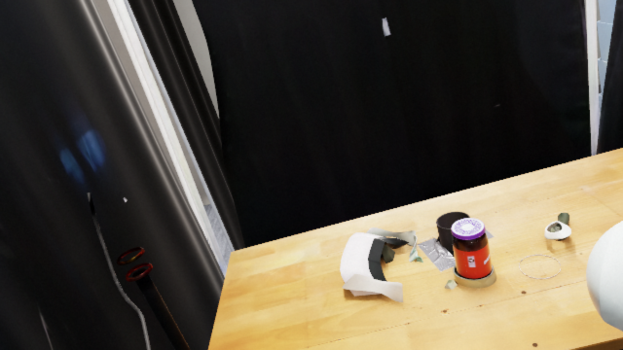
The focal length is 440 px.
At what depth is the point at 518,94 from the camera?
1.462 metres

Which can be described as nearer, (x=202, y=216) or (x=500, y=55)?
(x=500, y=55)

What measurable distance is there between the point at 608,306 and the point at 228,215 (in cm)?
181.7

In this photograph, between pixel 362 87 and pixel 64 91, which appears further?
pixel 362 87

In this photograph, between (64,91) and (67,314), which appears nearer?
(67,314)

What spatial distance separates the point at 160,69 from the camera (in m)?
1.891

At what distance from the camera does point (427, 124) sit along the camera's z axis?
4.934ft

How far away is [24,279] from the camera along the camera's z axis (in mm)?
591

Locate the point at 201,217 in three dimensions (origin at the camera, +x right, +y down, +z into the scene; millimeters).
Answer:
(-408, 156, 1643)

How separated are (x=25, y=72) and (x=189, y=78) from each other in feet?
2.727

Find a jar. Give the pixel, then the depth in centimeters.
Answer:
[468,260], 90.5 centimeters

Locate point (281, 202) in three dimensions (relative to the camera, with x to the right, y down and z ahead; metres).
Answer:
(-0.105, 0.099, 1.580)

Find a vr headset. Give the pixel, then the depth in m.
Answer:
[369,250], 1.027 m

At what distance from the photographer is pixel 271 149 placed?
1481mm

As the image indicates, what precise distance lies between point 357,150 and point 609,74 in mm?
787

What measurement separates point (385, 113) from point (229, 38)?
20.83 inches

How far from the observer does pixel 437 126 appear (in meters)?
1.501

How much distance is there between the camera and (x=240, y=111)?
136.2cm

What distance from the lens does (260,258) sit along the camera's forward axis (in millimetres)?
1270
